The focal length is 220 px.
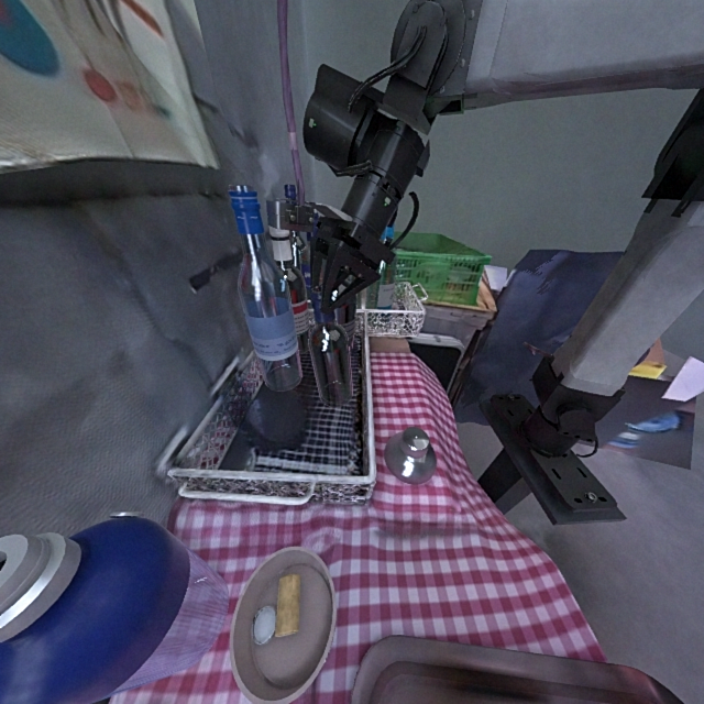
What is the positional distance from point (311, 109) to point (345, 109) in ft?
0.12

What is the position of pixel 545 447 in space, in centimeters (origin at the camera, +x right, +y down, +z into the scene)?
(30.0, 14.8, 34.4)

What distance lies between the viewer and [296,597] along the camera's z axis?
23.5 cm

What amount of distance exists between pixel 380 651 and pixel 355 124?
0.52 metres

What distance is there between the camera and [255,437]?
354mm

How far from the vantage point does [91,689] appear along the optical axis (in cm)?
11.7

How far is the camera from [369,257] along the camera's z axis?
238 mm

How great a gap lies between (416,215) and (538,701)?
1.616 ft

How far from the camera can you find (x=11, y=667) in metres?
0.10

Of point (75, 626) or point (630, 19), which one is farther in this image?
point (630, 19)

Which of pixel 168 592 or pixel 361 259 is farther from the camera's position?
pixel 361 259

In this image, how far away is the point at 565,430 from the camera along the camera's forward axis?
30.2cm

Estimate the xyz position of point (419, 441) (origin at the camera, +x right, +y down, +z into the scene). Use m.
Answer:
(0.090, 0.119, 0.294)

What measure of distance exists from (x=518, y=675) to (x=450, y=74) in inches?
20.88

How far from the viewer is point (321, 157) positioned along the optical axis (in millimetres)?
257

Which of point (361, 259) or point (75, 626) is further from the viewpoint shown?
point (361, 259)

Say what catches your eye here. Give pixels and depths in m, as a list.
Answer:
- white wire crate (334,464): 0.323 m
- round open container (255,666): 0.211 m
- clear bottle (271,310): 0.325 m

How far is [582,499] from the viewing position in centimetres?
30.1
